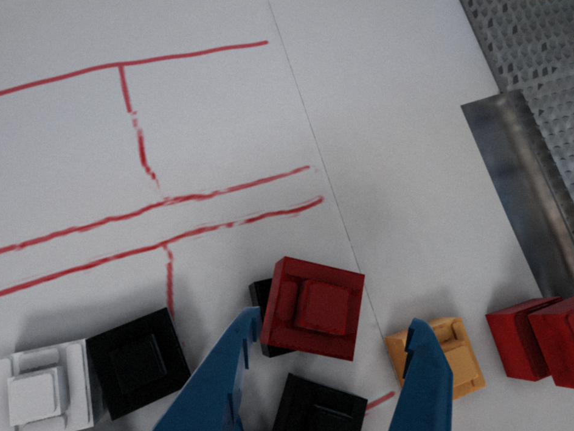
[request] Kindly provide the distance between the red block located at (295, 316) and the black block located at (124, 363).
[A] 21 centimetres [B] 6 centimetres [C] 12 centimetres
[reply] [B]
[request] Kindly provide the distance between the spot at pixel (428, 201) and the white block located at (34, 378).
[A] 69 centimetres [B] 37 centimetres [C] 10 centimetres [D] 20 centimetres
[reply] [D]
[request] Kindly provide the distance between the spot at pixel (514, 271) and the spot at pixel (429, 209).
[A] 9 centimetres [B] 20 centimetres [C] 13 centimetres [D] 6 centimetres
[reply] [D]
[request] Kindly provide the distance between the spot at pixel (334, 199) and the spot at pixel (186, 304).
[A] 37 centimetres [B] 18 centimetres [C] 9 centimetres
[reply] [C]
